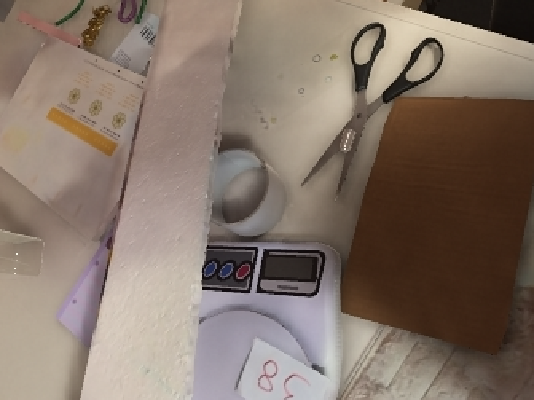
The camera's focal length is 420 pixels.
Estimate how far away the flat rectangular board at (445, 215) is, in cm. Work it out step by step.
True size ~ 21.9 cm
Endpoints: (417, 333), (475, 97)
Size in the image = sqrt((475 - 417)**2 + (333 - 97)**2) = 243 px
Depth = focal length * true size / size in the image = 420 * 21.9 / 243 = 37.9 cm
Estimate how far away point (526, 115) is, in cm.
36.4
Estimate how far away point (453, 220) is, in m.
0.364
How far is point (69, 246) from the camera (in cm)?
52.0
